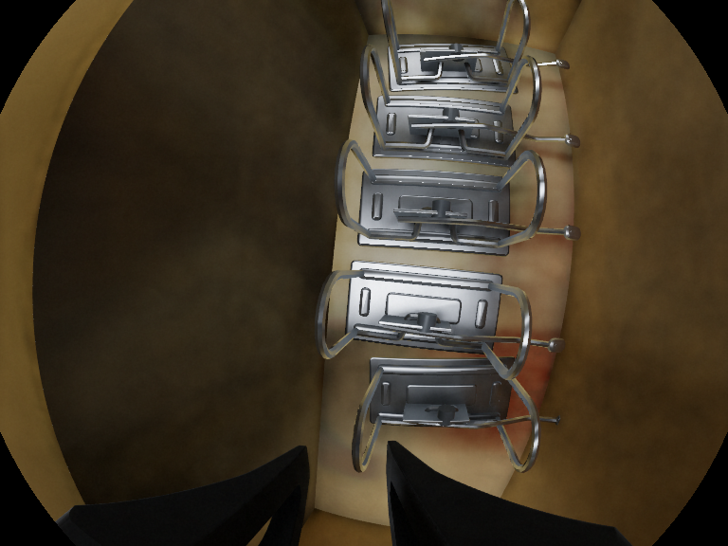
Depth estimate for point 464,384, please. Report lengths in cm. Answer in a sentence.
=> The distance between the lens and point 464,384 is 13.3 centimetres.
When you look at this photo, can you tell me which of the two, point 77,227 or the ring mechanism seen at 390,382, is positioned farther away from the camera that took it? Answer in a sentence.
=> Comparing the ring mechanism seen at 390,382 and point 77,227, the more distant object is the ring mechanism seen at 390,382.
How far away does point 503,260 sit from the point where this was shot? Report lengths in cm. Answer in a sentence.
=> Along the camera's viewing axis, point 503,260 is 13.0 centimetres out.
